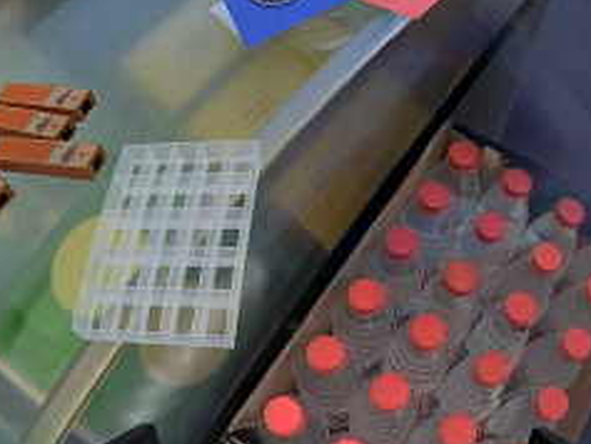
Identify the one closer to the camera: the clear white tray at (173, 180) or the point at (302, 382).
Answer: clear white tray at (173, 180)
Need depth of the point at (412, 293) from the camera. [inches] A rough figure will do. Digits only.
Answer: 20
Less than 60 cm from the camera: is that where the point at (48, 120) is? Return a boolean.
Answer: true
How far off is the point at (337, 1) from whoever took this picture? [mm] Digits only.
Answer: 310
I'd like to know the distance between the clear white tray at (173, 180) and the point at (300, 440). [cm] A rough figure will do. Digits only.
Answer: 27
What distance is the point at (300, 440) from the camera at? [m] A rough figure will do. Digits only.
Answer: 0.40
